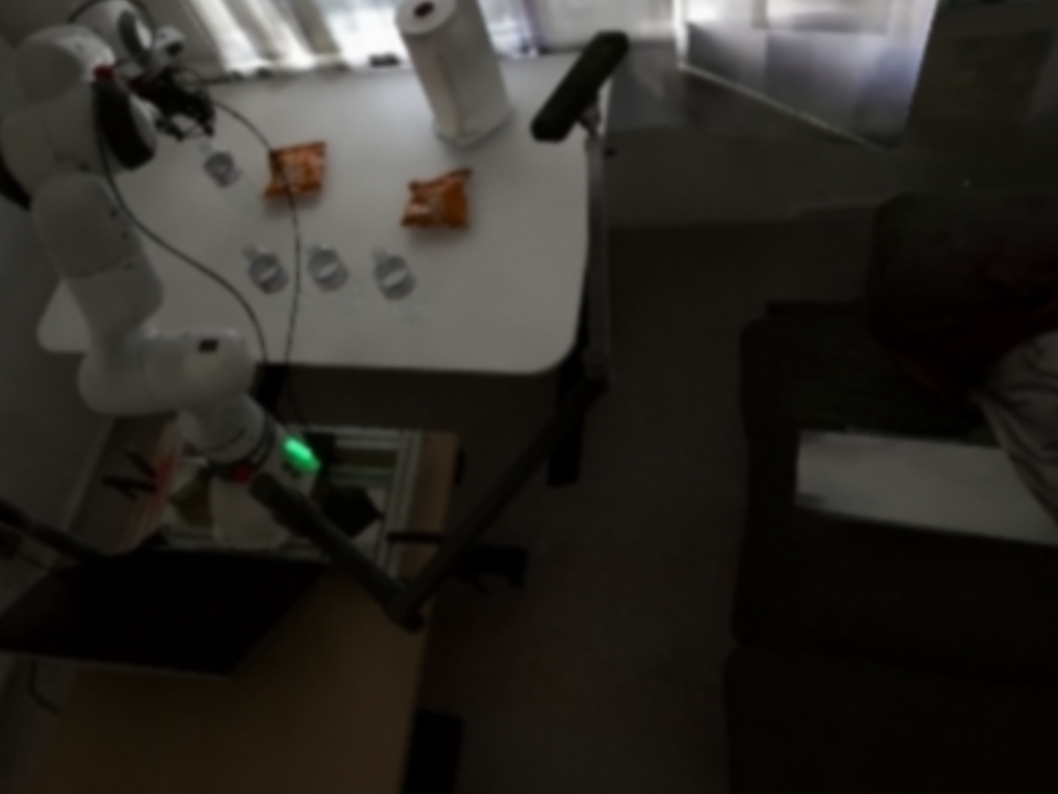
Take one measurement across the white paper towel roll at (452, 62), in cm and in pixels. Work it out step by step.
Physical size ~ 15.4 cm
Edge pixels: (418, 77), (492, 46)
Size in the image = sqrt((492 - 418)**2 + (77 - 46)**2) = 80 px
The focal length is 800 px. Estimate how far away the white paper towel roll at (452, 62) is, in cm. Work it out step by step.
Depth = focal length * physical size / size in the image = 800 * 15.4 / 80 = 154.0 cm
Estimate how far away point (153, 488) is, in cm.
145.1
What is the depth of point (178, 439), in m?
1.523
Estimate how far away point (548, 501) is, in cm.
203.2
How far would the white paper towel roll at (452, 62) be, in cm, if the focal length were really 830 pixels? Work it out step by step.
Depth = focal length * physical size / size in the image = 830 * 15.4 / 80 = 159.8 cm
